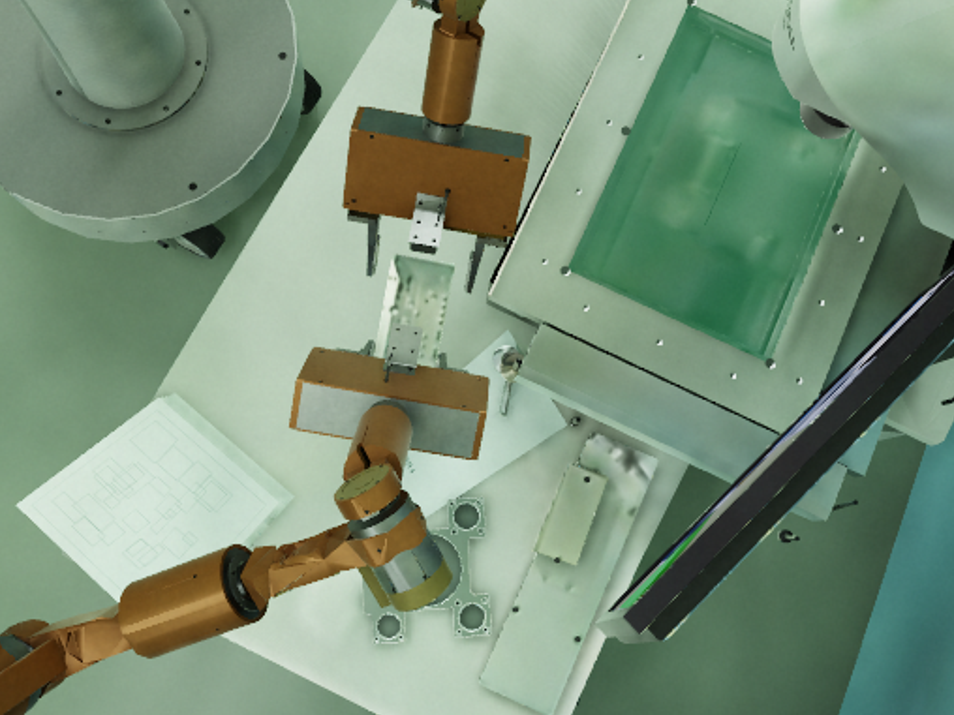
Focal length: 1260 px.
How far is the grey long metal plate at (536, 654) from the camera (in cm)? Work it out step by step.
Real size ≈ 31.1 cm
Opposite edges: (514, 699), (627, 446)
Apparent size = √((627 - 514)² + (699 - 446)²) = 277 px
Distance = focal length · real size / apparent size = 1260 · 31.1 / 277 = 141.5 cm
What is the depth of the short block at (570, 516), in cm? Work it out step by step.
Real size ≈ 10.7 cm
Opposite edges: (554, 557), (589, 469)
Apparent size = √((589 - 554)² + (557 - 469)²) = 95 px
Distance = focal length · real size / apparent size = 1260 · 10.7 / 95 = 141.9 cm
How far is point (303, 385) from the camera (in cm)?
101.3
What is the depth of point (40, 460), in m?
2.11
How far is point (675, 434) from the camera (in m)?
1.26
